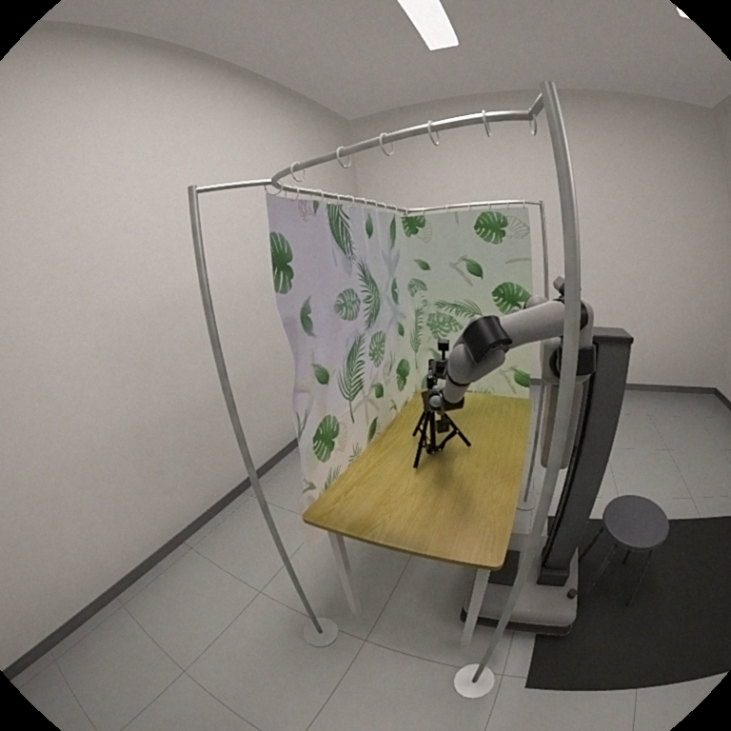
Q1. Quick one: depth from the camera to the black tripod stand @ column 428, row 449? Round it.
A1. About 1.1 m.

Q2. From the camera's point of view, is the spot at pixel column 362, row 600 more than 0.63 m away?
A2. Yep

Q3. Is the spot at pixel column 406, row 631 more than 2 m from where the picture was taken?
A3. Nope

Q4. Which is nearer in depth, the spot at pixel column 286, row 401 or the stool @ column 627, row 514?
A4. The stool @ column 627, row 514 is in front.

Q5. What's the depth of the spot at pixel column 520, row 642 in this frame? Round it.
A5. Close to 0.9 m.

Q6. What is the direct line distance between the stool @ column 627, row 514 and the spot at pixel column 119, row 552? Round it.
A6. Roughly 2.5 m in a straight line.

